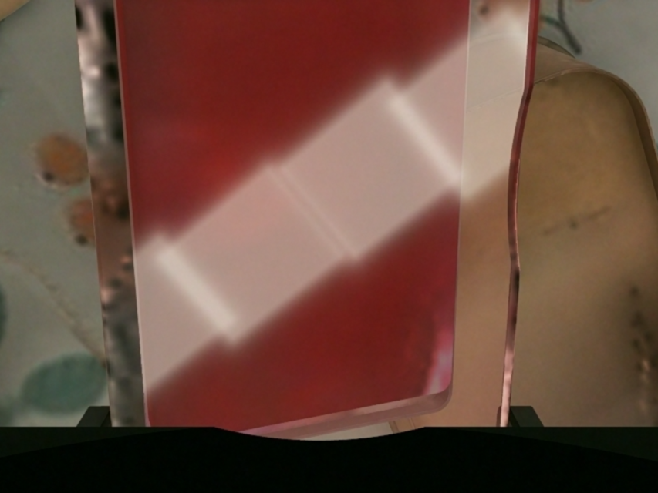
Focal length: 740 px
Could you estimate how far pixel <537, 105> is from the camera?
About 228 mm.
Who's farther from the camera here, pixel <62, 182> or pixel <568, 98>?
Pixel <62, 182>.
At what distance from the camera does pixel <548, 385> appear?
About 254 mm.
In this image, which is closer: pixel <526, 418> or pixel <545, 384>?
Pixel <526, 418>.
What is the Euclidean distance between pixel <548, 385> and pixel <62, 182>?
About 187 mm.
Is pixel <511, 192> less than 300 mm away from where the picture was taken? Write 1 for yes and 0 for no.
1
